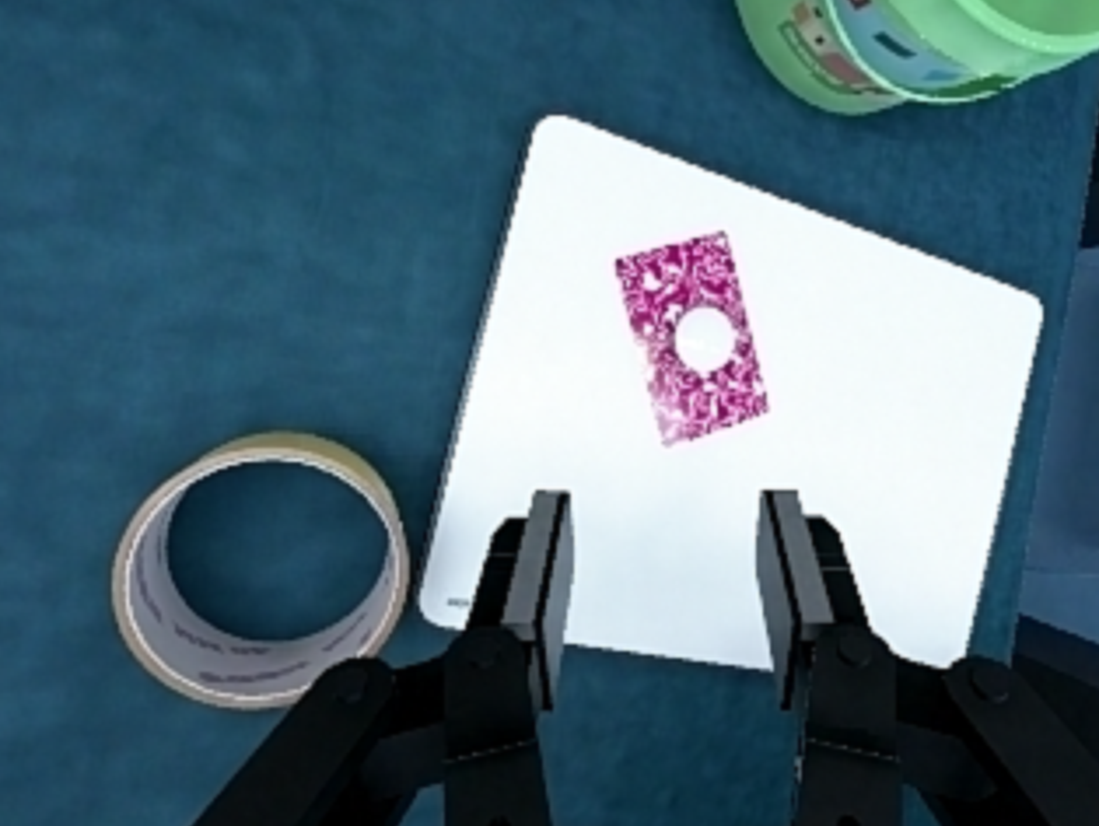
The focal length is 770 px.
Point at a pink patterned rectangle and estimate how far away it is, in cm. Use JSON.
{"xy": [736, 386], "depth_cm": 35.4}
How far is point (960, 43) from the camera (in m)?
0.27
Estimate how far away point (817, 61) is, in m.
0.33
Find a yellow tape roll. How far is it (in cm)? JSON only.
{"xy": [211, 663], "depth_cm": 26.2}
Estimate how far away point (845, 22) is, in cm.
29.5
